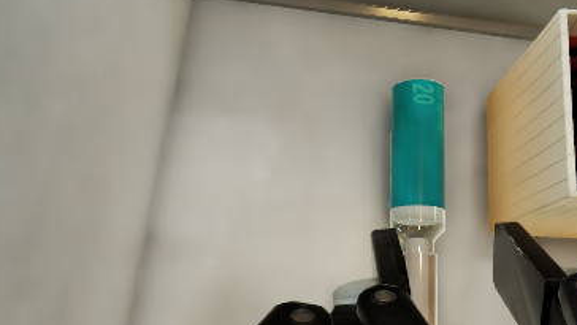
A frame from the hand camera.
> Relative to the camera, is pixel x=384, y=309 nearer than pixel x=232, y=87? Yes or no?
Yes
> Relative to the camera, is pixel x=401, y=22 nearer than pixel x=143, y=146? Yes or no?
No
> Quick one: depth of pixel x=346, y=126?
Approximately 0.255 m
